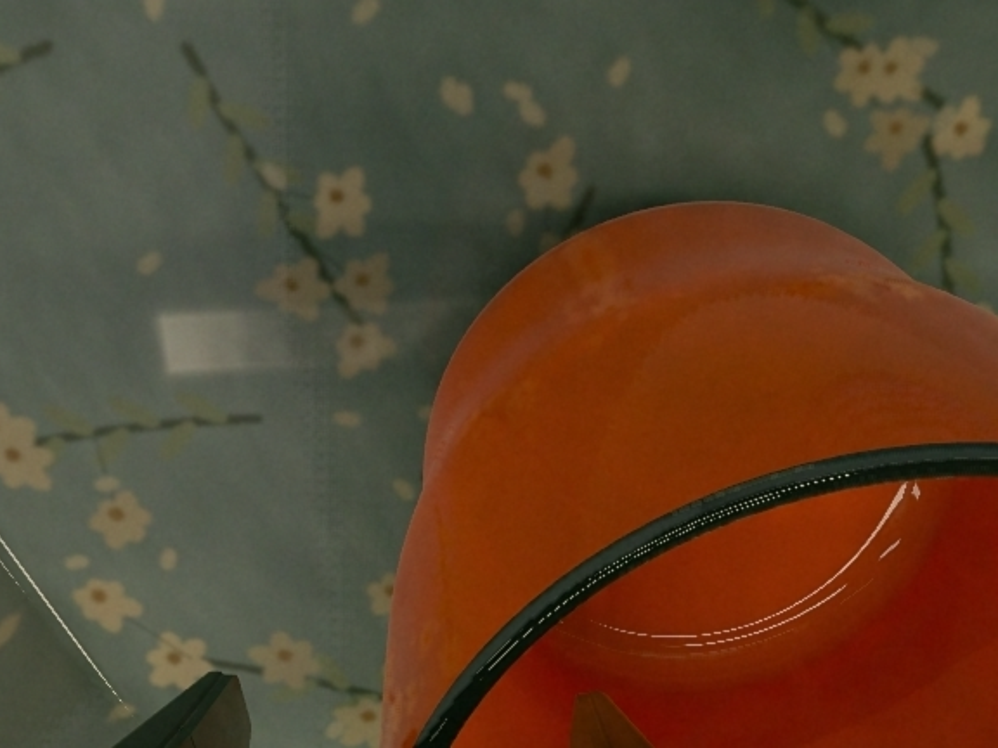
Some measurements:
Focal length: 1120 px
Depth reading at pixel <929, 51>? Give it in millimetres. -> 155 mm
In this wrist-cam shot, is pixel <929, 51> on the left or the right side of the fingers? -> Right
